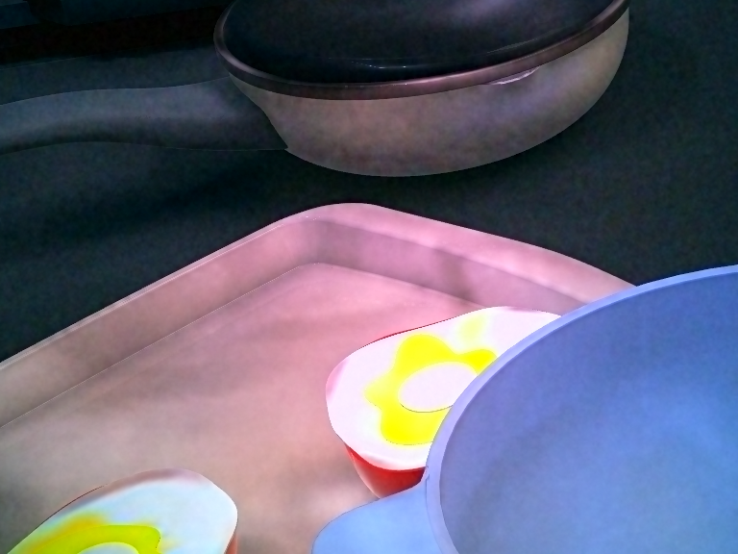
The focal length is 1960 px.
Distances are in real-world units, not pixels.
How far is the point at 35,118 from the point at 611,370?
215 millimetres

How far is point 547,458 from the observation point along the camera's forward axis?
36.3 cm

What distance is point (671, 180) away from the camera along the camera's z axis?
520mm

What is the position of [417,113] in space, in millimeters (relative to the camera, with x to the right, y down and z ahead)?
(13, -43, 513)

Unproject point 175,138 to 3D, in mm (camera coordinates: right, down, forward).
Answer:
(-53, -38, 535)

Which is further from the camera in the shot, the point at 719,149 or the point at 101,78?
the point at 101,78

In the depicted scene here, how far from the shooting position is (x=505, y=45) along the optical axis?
51.2 centimetres

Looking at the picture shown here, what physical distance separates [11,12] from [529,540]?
0.361m

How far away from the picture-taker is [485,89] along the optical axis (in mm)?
511

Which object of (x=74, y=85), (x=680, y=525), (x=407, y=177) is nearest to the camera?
(x=680, y=525)

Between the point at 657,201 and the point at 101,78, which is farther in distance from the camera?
the point at 101,78

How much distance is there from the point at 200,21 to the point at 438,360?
12.24 inches

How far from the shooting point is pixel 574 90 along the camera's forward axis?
527 mm

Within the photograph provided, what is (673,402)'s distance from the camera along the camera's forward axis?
37.4cm

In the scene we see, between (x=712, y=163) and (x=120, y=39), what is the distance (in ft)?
0.799

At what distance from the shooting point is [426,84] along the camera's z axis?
0.507 m

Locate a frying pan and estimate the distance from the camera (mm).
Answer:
(443,117), 514 mm

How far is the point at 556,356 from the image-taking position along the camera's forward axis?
14.06 inches
